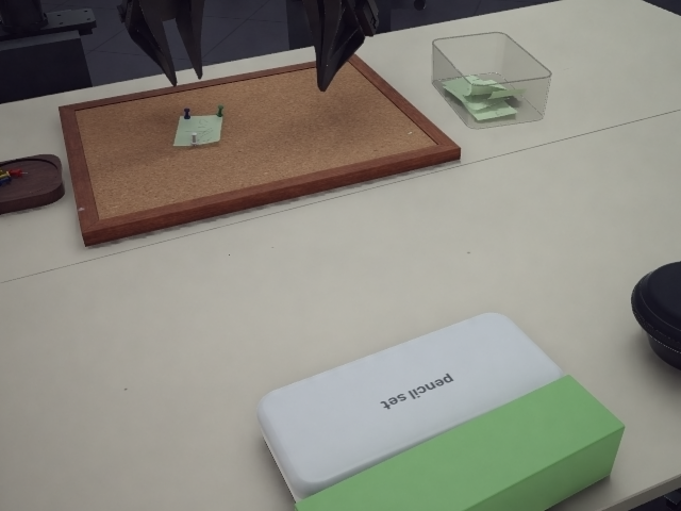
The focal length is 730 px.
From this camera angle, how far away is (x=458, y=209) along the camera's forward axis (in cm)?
71.6

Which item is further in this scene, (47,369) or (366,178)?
(366,178)

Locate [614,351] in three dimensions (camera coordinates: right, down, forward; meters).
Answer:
(0.208, 0.073, 0.551)

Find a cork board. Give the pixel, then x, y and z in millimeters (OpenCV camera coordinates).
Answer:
(292,151), at (-53, -113, 793)

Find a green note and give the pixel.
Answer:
(211, 125)

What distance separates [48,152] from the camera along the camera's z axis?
0.837 m

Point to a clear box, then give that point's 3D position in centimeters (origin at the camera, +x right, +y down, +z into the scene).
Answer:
[509, 95], at (19.2, -18.2, 82.7)

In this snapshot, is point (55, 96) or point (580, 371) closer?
point (580, 371)

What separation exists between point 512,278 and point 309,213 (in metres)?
0.211

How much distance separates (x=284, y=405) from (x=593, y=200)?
405 mm

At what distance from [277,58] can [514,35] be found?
35.6 cm

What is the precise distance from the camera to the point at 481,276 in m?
0.630

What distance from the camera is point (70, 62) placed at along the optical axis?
3.522 ft

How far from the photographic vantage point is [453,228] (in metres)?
0.690

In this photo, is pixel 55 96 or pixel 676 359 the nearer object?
pixel 676 359

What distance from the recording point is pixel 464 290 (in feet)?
2.021

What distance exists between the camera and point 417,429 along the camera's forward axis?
459 millimetres

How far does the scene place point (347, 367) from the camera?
50.4 cm

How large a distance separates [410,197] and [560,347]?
0.793ft

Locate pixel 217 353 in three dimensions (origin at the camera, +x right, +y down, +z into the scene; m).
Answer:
(-0.095, 0.076, 0.564)
